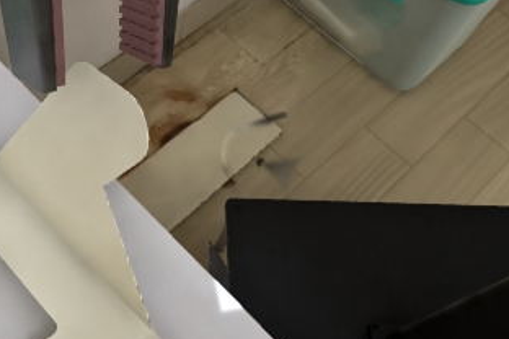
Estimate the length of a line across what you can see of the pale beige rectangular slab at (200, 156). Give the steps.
Real span: about 15.2 cm
Edge pixels: (181, 135), (224, 183)
Apparent span = sqrt((224 - 181)^2 + (183 - 135)^2) = 64 px
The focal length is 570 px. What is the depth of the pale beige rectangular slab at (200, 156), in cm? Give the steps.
Distance from the camera = focal length * real span / apparent span = 570 * 15.2 / 64 = 135.4 cm
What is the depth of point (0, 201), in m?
0.25
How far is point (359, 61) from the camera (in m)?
1.43
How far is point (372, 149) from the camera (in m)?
1.34
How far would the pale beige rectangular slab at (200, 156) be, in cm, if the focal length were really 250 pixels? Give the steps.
Distance from the camera = focal length * real span / apparent span = 250 * 15.2 / 64 = 59.4 cm
